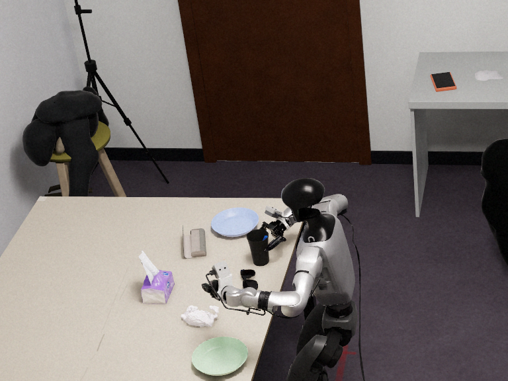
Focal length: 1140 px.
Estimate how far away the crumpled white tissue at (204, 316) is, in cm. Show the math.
Physical size ~ 13.2 cm
Edges: (181, 316), (217, 316)
Size in the image = 217 - 181 = 36 px
Depth = focal length * physical size / size in the image = 1140 * 13.2 / 36 = 418.0 cm
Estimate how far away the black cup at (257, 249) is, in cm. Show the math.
Physical size ~ 13.3 cm
Edges: (257, 229), (258, 265)
Size in the image = sqrt((258 - 257)**2 + (265 - 229)**2) = 36 px
Depth = focal length * physical size / size in the image = 1140 * 13.3 / 36 = 421.2 cm
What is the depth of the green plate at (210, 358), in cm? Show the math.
Physical size ~ 18.6 cm
Edges: (191, 356), (247, 356)
Size in the image = 247 - 191 = 56 px
Depth = focal length * physical size / size in the image = 1140 * 18.6 / 56 = 378.6 cm
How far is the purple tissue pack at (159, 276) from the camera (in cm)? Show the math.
Physical size ~ 9.7 cm
Edges: (145, 277), (172, 276)
Size in the image = sqrt((172 - 145)**2 + (277 - 276)**2) = 27 px
Depth = focal length * physical size / size in the image = 1140 * 9.7 / 27 = 409.6 cm
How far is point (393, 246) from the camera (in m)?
5.516
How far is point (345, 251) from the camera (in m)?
3.890
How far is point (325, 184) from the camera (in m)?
6.054
